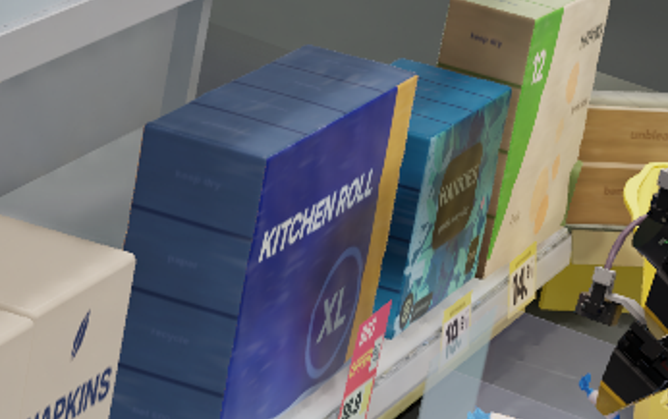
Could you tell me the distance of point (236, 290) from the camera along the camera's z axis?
3246mm

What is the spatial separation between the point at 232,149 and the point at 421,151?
0.494m

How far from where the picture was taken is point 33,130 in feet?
13.139

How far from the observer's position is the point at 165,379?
3288mm

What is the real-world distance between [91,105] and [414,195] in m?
0.593

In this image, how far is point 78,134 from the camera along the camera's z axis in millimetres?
4136

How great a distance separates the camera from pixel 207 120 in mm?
3285

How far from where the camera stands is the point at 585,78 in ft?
13.597

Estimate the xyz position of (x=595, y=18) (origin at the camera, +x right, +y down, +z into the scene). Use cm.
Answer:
(29.6, -21.7, 411.4)

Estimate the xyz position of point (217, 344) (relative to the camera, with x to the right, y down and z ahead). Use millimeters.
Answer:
(-105, 122, 3264)

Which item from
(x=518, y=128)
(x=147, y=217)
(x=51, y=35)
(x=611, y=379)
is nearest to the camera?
(x=51, y=35)

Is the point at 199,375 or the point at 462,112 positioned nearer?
the point at 199,375

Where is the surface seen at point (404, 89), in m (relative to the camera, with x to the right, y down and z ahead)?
(0.069, -0.117, 3.555)

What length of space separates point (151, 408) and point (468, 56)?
795 millimetres

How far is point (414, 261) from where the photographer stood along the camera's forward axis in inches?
147.01

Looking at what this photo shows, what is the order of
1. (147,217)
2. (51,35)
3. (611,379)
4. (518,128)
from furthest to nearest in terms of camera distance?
(518,128)
(611,379)
(147,217)
(51,35)

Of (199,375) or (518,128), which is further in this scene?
(518,128)

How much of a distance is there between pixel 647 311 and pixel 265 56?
6.507 feet

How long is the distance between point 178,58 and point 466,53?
0.527 meters

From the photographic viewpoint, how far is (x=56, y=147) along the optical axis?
160.83 inches

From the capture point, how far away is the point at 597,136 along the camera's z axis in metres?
4.236

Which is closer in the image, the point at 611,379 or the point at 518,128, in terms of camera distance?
the point at 611,379

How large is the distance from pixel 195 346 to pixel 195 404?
5.4 centimetres
